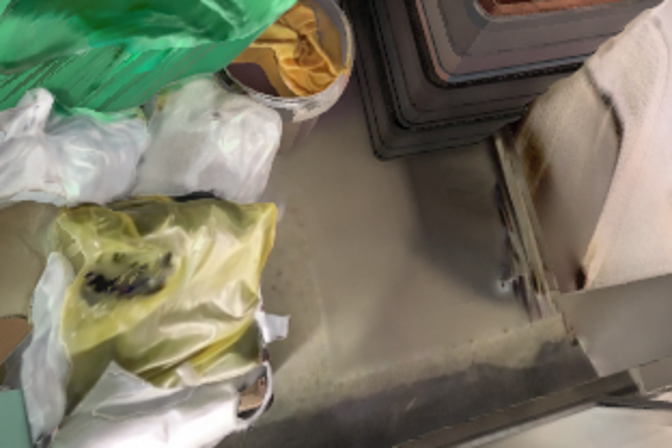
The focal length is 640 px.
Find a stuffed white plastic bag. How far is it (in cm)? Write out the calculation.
Pixel: (218, 121)
Endpoints: (146, 134), (279, 141)
Apparent size = sqrt((279 - 146)**2 + (141 - 134)**2) = 133 px
Real size ~ 24.1 cm
Depth = focal length * real size / apparent size = 640 * 24.1 / 133 = 116.0 cm
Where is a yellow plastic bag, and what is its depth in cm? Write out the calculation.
Pixel: (205, 304)
Endpoints: (166, 196), (168, 404)
Apparent size = sqrt((168 - 166)**2 + (404 - 196)**2) = 208 px
Real size ~ 35.9 cm
Depth = focal length * real size / apparent size = 640 * 35.9 / 208 = 110.5 cm
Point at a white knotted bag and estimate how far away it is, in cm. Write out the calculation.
Pixel: (63, 160)
Endpoints: (31, 90), (47, 202)
Apparent size = sqrt((47 - 31)**2 + (202 - 90)**2) = 113 px
Real size ~ 17.9 cm
Depth = focal length * real size / apparent size = 640 * 17.9 / 113 = 101.4 cm
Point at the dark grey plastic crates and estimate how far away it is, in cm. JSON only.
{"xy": [481, 50], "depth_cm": 113.5}
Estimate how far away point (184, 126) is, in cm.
117.9
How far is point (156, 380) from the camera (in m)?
1.116
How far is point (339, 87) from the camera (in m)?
1.368
